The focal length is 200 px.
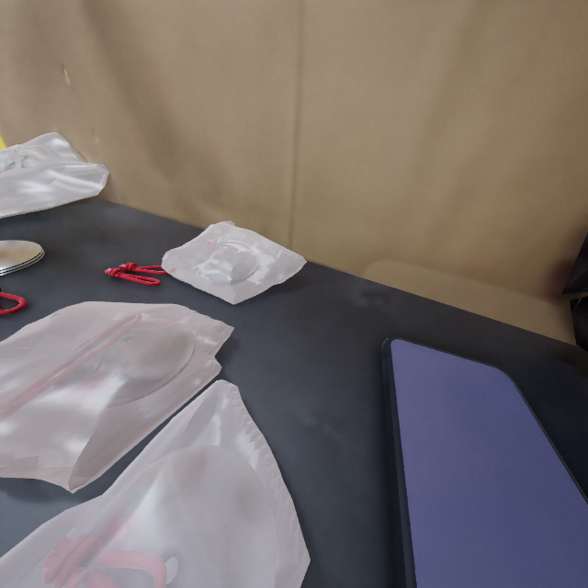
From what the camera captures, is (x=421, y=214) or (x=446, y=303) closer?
(x=421, y=214)

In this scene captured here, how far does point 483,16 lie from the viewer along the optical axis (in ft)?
0.319

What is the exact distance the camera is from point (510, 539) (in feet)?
0.206

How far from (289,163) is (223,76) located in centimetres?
7.6

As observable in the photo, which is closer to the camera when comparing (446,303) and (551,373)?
(551,373)

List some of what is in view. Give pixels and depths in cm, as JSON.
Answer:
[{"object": "translucent bag", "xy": [227, 252], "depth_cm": 14.9}, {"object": "silver disc", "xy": [8, 255], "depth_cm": 14.3}]

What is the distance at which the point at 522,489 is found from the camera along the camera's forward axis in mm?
73

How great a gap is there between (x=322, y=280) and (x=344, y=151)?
98mm

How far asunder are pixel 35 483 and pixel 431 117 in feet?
0.789

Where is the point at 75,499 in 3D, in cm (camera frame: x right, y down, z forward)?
(-6.8, 6.4, 6.4)

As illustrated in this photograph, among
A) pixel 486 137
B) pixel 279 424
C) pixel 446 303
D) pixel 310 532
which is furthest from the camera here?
pixel 446 303

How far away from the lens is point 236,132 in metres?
0.169

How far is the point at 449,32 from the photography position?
10.3cm

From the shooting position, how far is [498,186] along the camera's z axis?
0.126 m

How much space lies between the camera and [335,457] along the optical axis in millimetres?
81

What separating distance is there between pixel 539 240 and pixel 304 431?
185mm

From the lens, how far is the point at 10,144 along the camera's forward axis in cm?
30.0

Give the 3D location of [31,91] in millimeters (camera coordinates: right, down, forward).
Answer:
(-302, -233, 235)
